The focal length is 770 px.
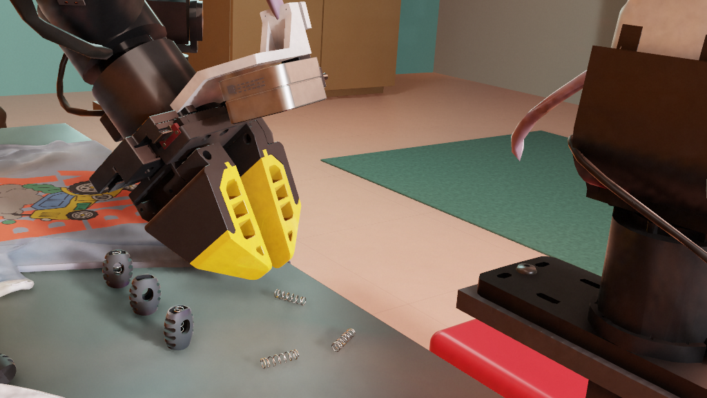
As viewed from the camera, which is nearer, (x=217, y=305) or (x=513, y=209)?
(x=217, y=305)

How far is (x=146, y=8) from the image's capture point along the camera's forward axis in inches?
17.62

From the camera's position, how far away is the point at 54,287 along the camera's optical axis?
438 mm

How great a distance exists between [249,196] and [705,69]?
254 mm

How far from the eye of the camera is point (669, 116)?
0.328 meters

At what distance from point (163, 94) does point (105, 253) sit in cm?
11.2

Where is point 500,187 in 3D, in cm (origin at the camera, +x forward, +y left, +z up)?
(230.9, -44.2, 3.4)

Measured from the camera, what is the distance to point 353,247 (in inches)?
70.07

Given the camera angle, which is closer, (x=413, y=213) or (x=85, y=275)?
(x=85, y=275)

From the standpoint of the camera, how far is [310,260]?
1692 millimetres

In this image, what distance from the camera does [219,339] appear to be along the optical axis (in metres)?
0.392

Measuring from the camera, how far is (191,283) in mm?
454

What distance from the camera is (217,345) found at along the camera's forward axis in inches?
15.18

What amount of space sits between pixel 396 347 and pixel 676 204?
151 mm

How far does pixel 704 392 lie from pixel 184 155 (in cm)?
28.4

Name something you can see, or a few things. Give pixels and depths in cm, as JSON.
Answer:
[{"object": "dark grey housing", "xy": [171, 324], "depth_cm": 37.0}]

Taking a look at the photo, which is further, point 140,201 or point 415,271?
point 415,271

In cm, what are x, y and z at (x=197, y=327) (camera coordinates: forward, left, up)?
(40.3, 8.2, -6.7)
